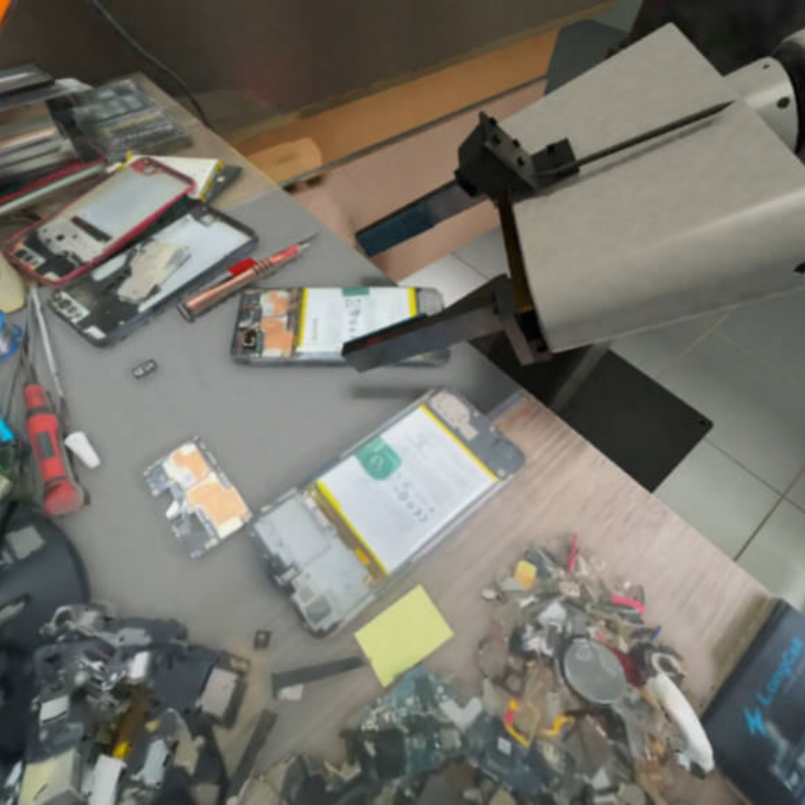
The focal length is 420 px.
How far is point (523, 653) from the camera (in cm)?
19.7
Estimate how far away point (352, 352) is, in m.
0.233
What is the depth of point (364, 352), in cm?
23.2
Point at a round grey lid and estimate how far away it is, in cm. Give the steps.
Position in the image: (579, 671)
Edge pixels: (571, 690), (612, 649)
Size in the image = √((612 - 571)² + (690 - 649)²) = 58 px
True size ≈ 2.7 cm
Distance = focal length × true size / size in the image = 420 × 2.7 / 58 = 19.6 cm
